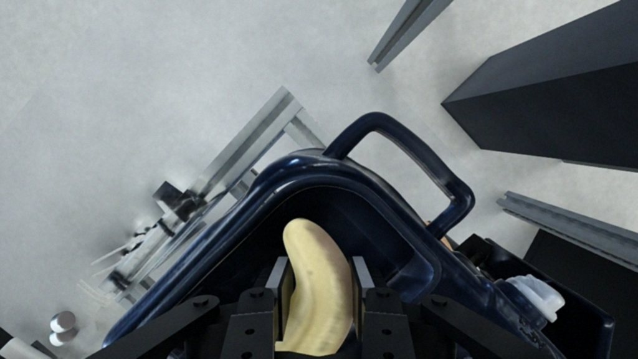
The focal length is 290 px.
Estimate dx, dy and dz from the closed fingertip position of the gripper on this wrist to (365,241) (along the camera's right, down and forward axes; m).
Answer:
(0.026, -0.013, 0.028)

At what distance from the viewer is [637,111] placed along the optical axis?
279 mm

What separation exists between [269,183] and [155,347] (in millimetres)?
80

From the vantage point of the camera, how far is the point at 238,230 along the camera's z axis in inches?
5.75

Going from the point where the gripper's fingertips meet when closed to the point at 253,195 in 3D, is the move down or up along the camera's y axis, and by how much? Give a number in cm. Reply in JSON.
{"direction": "up", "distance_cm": 4.2}

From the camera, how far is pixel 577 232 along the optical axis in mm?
464

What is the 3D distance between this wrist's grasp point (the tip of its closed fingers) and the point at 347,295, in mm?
19

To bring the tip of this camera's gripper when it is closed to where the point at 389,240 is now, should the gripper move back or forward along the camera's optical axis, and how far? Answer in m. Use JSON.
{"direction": "forward", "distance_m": 0.028}

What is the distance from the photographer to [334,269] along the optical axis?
129mm

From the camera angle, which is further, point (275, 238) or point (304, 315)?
point (275, 238)

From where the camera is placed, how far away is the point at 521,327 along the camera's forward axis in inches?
6.11

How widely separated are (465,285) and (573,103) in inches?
12.42

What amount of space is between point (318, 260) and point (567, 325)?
25.4cm

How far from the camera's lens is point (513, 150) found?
1.779 ft

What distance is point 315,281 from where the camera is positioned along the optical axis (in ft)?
0.419

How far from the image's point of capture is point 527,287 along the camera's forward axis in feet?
0.539

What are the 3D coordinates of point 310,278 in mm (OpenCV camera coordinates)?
(-4, 43, 128)

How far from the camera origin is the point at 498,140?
1.842 ft

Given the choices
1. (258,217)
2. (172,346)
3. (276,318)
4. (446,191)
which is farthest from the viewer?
(446,191)

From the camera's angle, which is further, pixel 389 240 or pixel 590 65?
pixel 590 65

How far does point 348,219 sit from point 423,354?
8.3 centimetres

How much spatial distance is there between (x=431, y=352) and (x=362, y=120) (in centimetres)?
11.0

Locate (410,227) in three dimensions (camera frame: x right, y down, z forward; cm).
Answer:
(4.6, 2.4, 14.7)

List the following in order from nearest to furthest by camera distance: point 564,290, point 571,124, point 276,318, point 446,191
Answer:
point 276,318 < point 446,191 < point 564,290 < point 571,124

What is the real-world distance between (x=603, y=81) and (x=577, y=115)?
72 millimetres

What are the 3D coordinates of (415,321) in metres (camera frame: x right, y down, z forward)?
(0.032, 0.047, 0.098)

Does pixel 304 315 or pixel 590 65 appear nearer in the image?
pixel 304 315
